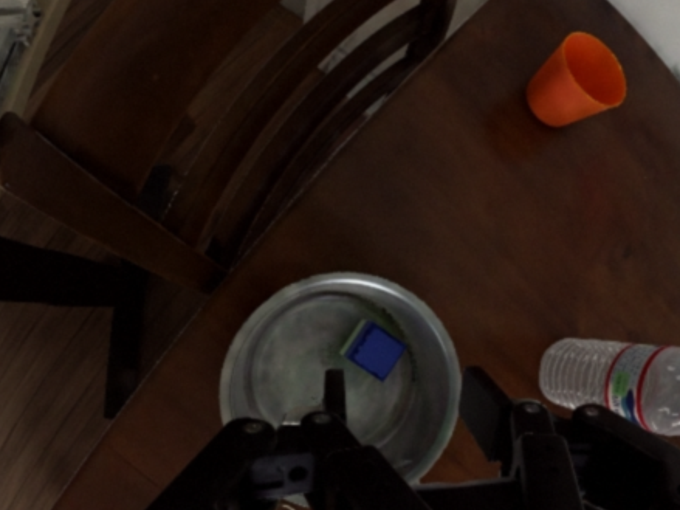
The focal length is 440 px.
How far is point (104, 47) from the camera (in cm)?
15.5
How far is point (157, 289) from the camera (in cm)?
103.1
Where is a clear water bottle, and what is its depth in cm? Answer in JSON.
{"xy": [607, 371], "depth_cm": 28.1}
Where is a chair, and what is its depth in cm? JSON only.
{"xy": [166, 37], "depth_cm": 18.5}
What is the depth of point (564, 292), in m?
0.385
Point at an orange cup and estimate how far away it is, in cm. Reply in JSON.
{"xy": [564, 87], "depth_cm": 32.4}
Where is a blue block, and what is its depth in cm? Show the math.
Position in the image: (363, 352)
Edge pixels: (356, 337), (396, 364)
Span in pixels = sqrt((396 - 356)^2 + (364 - 337)^2) = 48 px
True span ≈ 3.4 cm
Distance = focal length * true span / span in pixels = 440 * 3.4 / 48 = 31.2 cm
